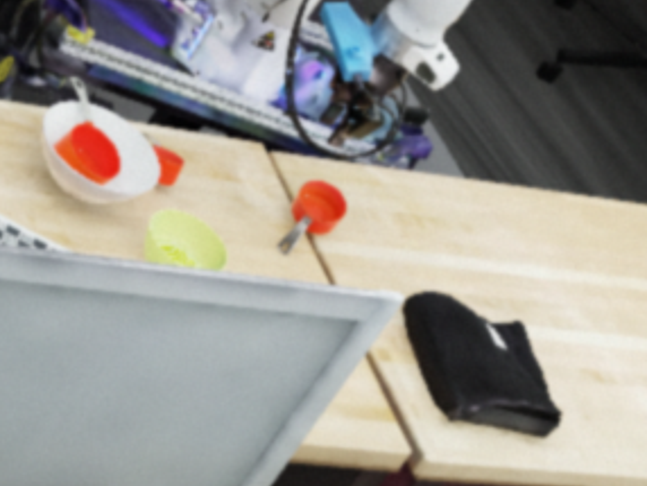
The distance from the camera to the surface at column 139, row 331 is 3.64 m.
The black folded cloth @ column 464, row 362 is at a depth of 4.43 m.
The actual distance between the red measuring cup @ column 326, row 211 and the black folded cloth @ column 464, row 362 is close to 0.32 m.
